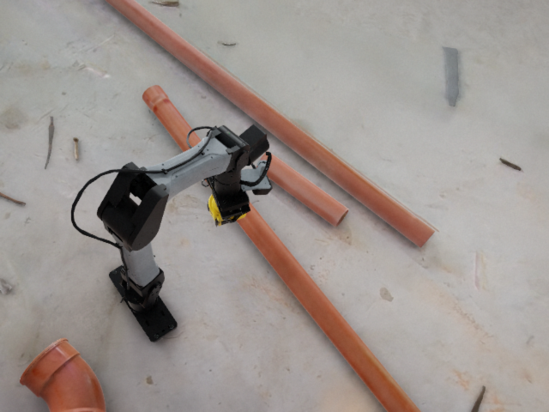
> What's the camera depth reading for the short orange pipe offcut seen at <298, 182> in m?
1.44 meters
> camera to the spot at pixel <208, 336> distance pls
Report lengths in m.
1.30 meters
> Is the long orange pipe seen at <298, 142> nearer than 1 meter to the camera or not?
no
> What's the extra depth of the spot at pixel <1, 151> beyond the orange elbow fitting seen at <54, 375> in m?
0.35 meters
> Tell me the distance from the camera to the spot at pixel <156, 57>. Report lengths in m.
1.66 meters
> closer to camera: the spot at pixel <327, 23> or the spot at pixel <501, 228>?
the spot at pixel <501, 228>
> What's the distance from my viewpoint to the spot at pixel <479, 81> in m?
1.72 meters
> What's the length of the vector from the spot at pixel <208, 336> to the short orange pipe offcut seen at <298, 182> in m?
0.44 meters
